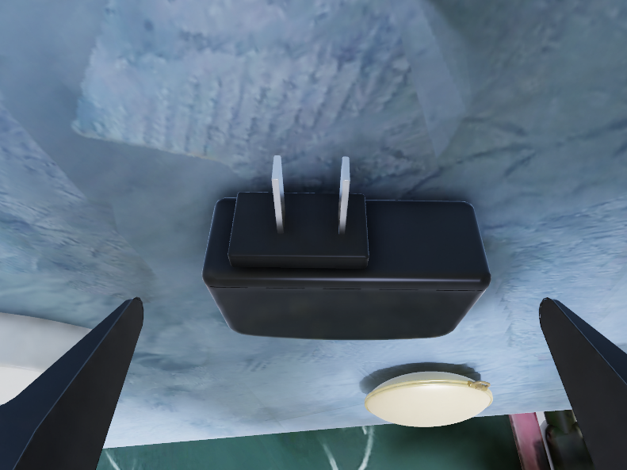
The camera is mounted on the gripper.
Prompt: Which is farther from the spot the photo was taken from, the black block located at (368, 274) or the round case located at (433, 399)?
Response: round case

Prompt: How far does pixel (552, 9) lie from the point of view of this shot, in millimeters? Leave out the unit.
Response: 68

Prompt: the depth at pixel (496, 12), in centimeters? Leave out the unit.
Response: 6.9

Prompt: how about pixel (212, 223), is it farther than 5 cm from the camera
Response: yes

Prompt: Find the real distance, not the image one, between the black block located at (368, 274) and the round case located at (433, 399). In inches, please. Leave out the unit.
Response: 4.4

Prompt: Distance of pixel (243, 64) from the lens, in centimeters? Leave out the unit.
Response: 7.7

